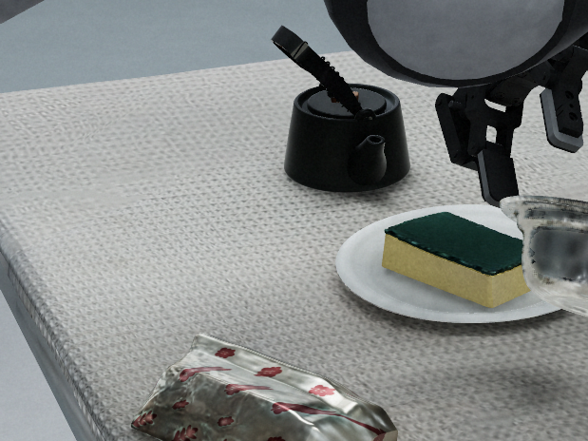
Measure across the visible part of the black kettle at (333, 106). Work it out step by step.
Real span ≈ 8.1 cm
Edges: (291, 111), (399, 100)
Apparent span = √((399 − 291)² + (111 − 100)²) = 109 px
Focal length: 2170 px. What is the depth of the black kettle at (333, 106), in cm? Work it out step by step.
Depth = focal length × real span / apparent span = 2170 × 8.1 / 109 = 161.3 cm
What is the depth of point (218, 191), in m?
1.601
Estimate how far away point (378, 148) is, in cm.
156.7
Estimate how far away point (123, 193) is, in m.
1.598
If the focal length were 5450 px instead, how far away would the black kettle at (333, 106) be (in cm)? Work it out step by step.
Depth = focal length × real span / apparent span = 5450 × 8.1 / 109 = 405.0 cm
